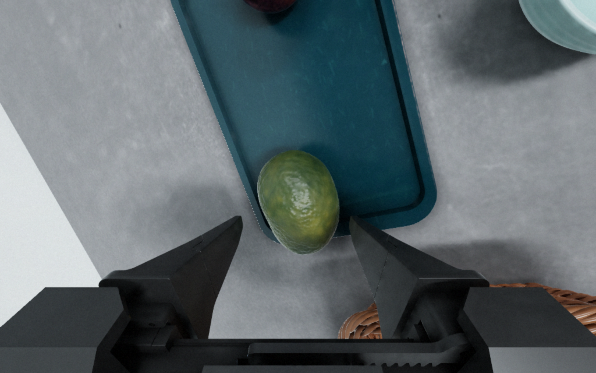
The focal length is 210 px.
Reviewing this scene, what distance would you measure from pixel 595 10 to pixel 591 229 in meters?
0.14

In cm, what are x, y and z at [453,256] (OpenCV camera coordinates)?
(13.5, 6.0, 18.3)

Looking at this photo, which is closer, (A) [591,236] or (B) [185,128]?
(A) [591,236]

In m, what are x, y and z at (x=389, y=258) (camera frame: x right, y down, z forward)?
(0.042, 0.034, 0.099)

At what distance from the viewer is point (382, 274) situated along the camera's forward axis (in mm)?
106

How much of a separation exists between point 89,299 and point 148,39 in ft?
0.82

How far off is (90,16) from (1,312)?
412 millimetres

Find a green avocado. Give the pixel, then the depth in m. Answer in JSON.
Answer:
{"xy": [281, 187], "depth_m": 0.140}

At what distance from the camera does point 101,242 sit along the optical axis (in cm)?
34.8

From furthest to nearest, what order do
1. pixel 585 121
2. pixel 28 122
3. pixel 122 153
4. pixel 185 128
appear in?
pixel 28 122, pixel 122 153, pixel 185 128, pixel 585 121

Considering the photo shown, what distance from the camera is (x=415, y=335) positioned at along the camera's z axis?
0.08 m

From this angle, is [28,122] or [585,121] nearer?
[585,121]

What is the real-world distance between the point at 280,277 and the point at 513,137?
0.24 m

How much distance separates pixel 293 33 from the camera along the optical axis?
167 millimetres

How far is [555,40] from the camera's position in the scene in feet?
0.35

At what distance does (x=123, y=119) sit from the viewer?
0.843 feet

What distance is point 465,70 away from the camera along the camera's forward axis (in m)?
0.15

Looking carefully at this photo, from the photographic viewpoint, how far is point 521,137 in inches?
5.79
